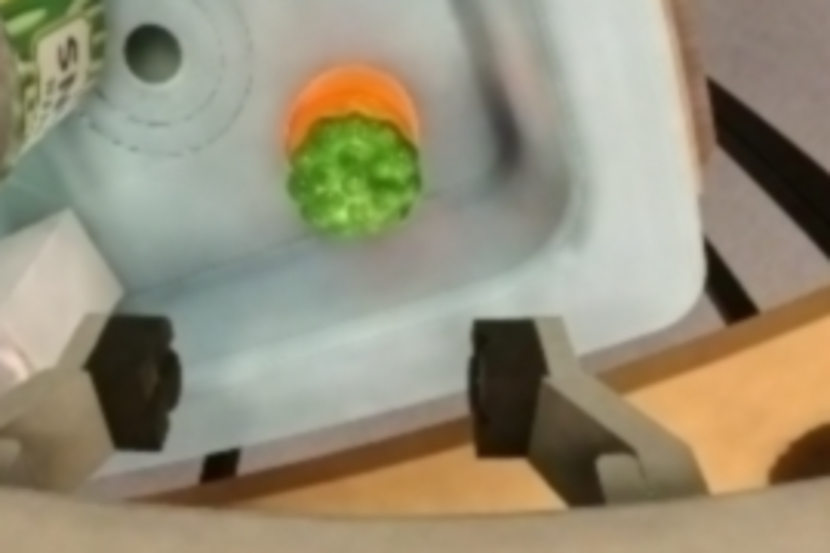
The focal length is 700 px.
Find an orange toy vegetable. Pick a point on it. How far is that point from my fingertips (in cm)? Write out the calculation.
Where the fingertips would meet: at (320, 344), depth ≈ 11.8 cm
Orange toy vegetable: at (342, 176), depth ≈ 15.9 cm
Ahead = object depth − fingertip depth = 15.9 − 11.8 = 4.1 cm
Right of the fingertips ≈ 0.1 cm
Down from the fingertips ≈ -3.2 cm
Total distance = √(ahead² + right² + down²) = √(4.1² + 0.1² + (-3.2)²) = 5.2 cm
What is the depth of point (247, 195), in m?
0.21
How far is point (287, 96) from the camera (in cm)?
19.5
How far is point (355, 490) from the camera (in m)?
0.35
